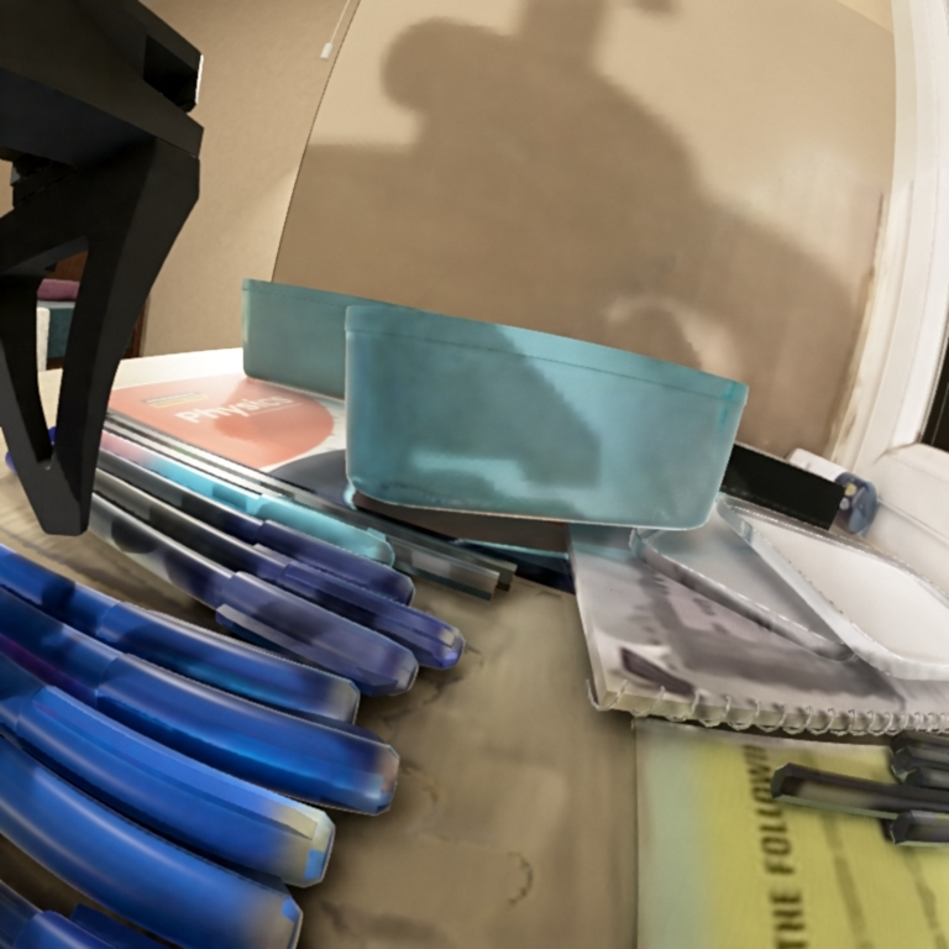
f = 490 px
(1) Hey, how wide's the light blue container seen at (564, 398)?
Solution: 0.054 meters.
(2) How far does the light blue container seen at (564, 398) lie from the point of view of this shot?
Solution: 0.137 meters.
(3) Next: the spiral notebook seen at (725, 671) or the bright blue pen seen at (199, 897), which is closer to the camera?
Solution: The bright blue pen.
